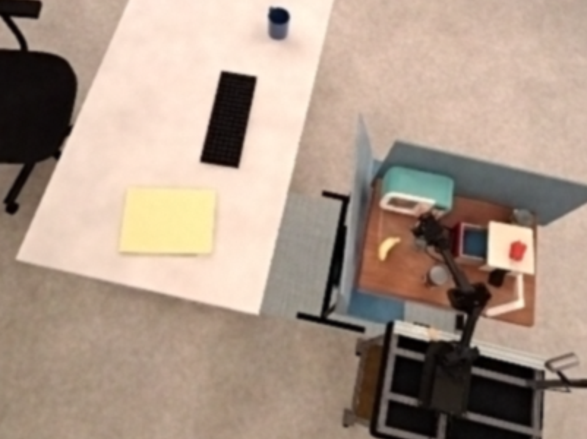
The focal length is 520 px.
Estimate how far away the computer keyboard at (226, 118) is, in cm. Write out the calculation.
Real size ≈ 12.7 cm
Opposite edges: (210, 115), (247, 123)
Size in the image = √((247 - 210)² + (123 - 115)²) = 38 px
Depth = focal length × real size / size in the image = 520 × 12.7 / 38 = 173.8 cm
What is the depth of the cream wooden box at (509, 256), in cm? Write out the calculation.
Real size ≈ 15.2 cm
Opposite edges: (487, 253), (534, 261)
Size in the image = √((534 - 487)² + (261 - 253)²) = 48 px
Depth = focal length × real size / size in the image = 520 × 15.2 / 48 = 164.7 cm
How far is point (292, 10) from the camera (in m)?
2.01
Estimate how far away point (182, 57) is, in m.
1.88
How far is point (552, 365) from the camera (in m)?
1.29
